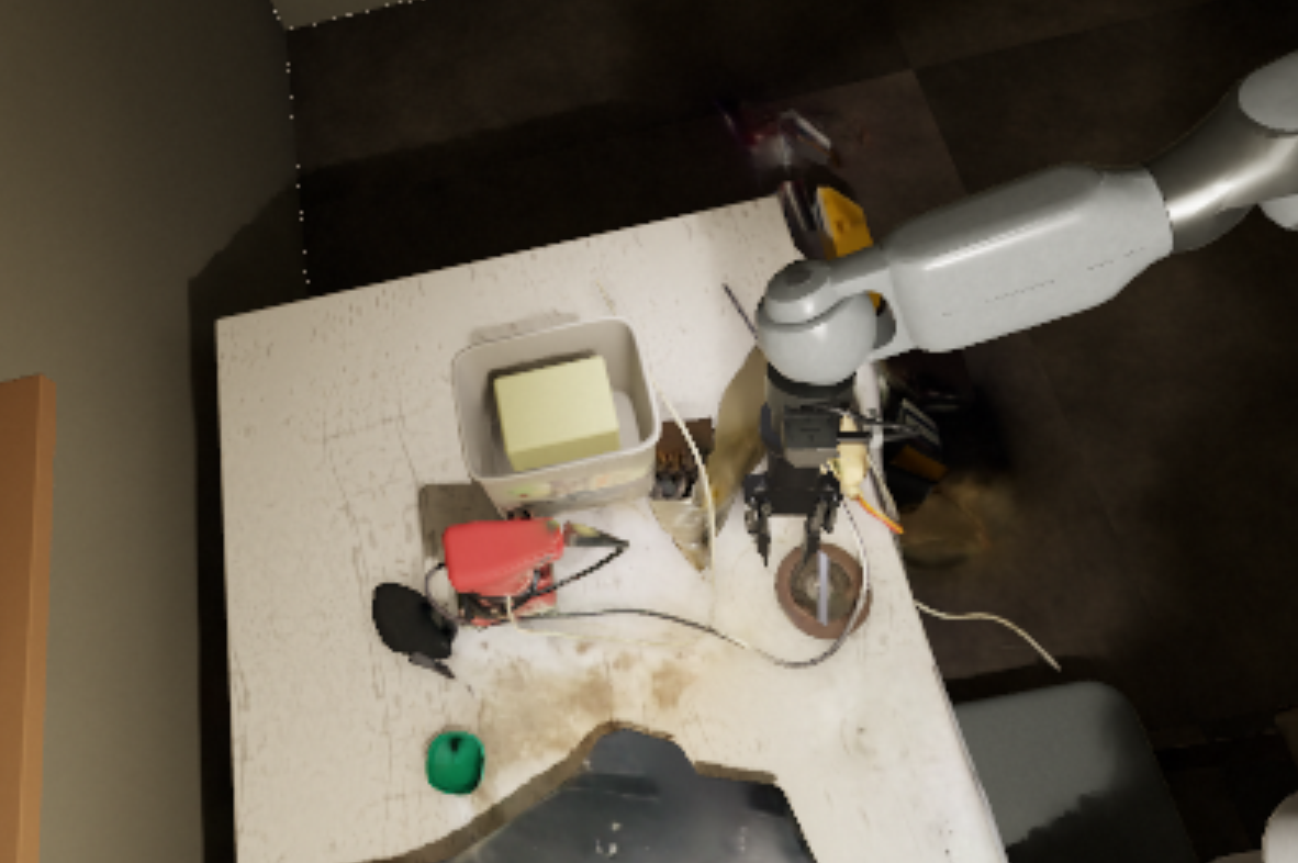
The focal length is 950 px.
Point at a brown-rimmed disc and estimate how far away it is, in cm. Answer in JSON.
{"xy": [838, 574], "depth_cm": 101.7}
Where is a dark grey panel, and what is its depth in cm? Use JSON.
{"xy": [647, 838], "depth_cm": 87.9}
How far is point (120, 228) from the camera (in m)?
1.31
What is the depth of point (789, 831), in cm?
87.3
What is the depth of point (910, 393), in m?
1.87
